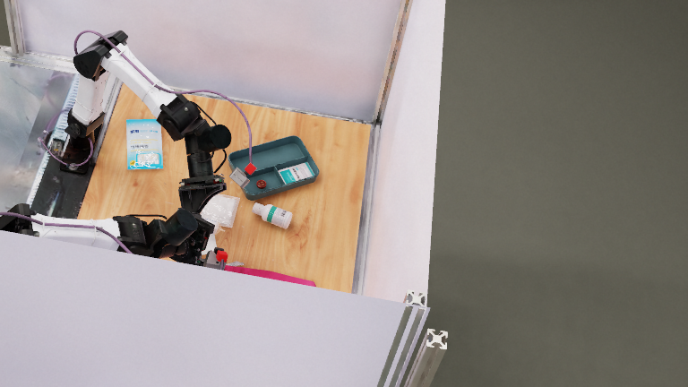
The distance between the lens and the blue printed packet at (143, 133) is 273 centimetres.
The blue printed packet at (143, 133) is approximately 9 centimetres in width.
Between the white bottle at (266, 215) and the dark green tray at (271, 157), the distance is 23 centimetres.
